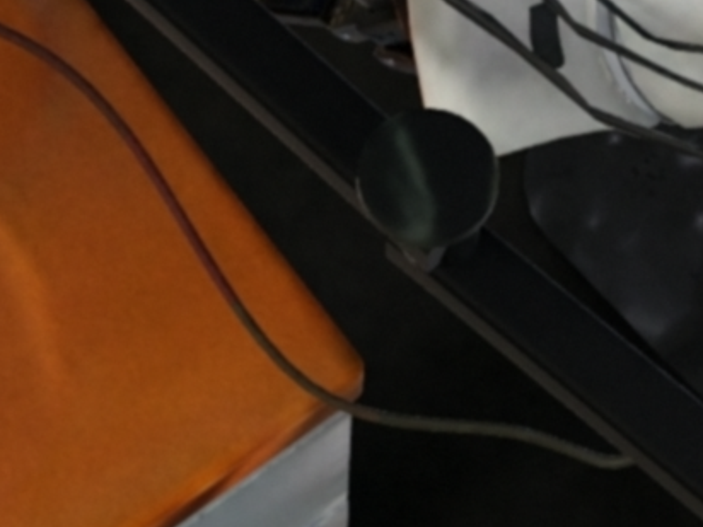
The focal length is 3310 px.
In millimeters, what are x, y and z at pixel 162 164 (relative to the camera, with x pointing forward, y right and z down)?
(1175, -67, -35)

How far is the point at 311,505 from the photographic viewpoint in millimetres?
1334

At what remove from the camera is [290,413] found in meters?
1.149

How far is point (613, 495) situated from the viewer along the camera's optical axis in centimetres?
171.1

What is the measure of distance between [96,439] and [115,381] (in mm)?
22

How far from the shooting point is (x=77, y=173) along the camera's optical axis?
1.174 m

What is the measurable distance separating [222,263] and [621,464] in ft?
0.658

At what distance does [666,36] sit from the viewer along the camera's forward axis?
920 millimetres

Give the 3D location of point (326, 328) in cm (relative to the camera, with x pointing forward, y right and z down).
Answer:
(115.8, -0.9, 2.3)

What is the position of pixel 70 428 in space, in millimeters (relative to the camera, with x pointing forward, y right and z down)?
(1145, -97, 57)

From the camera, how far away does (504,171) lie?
1.764 meters

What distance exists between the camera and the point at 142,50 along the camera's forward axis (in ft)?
5.848

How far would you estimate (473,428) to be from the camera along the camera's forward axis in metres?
1.018

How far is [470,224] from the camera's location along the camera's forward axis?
2.814 feet
